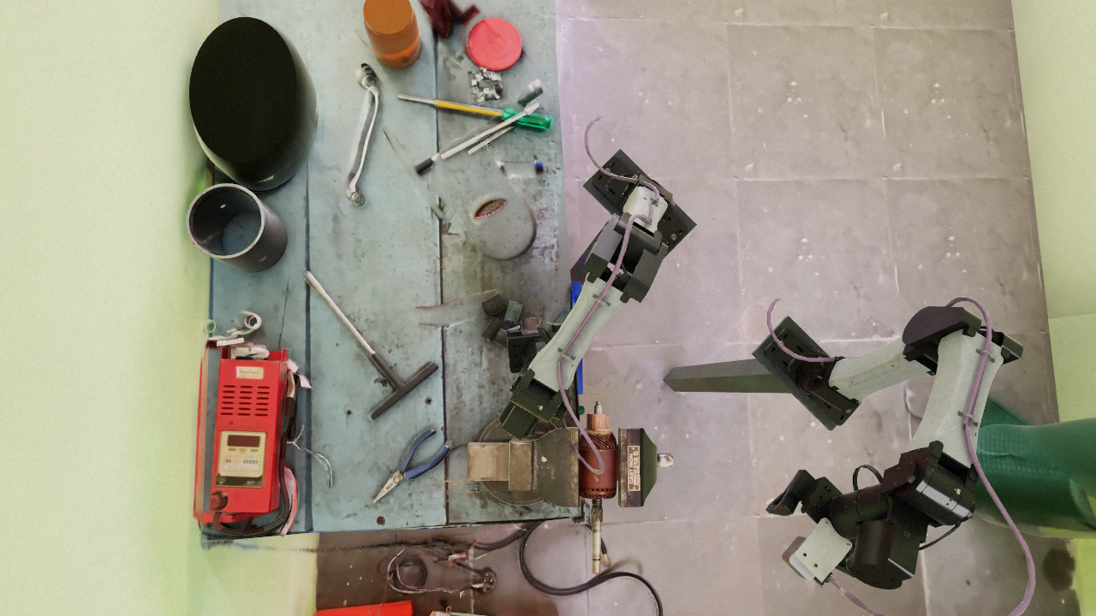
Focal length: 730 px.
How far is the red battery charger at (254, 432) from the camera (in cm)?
125.6
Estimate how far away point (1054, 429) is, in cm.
215.3
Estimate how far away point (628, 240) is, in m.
1.005
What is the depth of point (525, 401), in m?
1.050
